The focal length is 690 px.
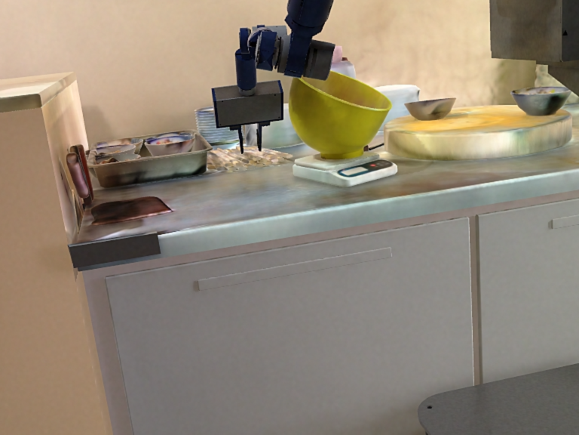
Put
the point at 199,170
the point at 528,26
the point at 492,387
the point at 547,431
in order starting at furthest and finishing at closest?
the point at 199,170
the point at 492,387
the point at 547,431
the point at 528,26

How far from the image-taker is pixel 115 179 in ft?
5.022

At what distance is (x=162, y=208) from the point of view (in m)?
1.282

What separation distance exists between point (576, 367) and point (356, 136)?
0.619 m

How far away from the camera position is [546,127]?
144.2 centimetres

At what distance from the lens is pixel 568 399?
1239 millimetres

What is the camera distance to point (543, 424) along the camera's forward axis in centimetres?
117.5

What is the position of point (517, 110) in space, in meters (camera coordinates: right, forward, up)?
(0.549, 1.664, 0.257)

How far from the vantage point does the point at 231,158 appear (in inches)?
64.96

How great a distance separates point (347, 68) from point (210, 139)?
411 millimetres

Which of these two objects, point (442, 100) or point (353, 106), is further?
point (442, 100)

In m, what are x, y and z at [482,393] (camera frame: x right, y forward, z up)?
(0.359, 1.287, -0.328)

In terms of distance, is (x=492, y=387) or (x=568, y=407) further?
(x=492, y=387)

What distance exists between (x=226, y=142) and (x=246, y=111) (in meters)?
0.304

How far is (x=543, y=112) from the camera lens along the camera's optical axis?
1.539 m

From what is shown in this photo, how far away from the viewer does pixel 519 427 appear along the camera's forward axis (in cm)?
117.6

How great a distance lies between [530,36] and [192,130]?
113.7 cm
